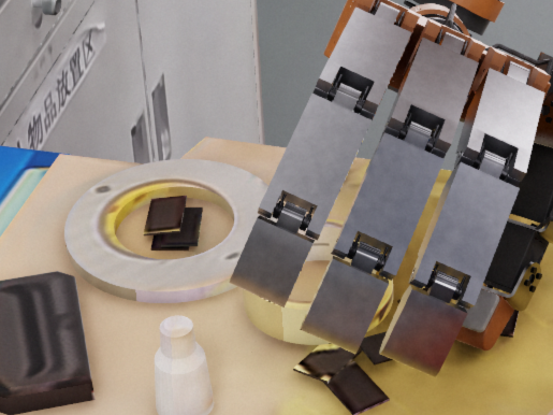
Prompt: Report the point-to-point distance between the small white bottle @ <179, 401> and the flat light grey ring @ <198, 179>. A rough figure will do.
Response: 0.22 metres

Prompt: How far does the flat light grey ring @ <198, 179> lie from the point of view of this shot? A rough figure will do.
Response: 1.07 metres

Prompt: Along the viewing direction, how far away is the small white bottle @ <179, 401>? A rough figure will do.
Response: 0.89 metres

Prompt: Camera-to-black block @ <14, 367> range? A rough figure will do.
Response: 0.92 metres

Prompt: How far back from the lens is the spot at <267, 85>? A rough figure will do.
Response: 2.65 metres

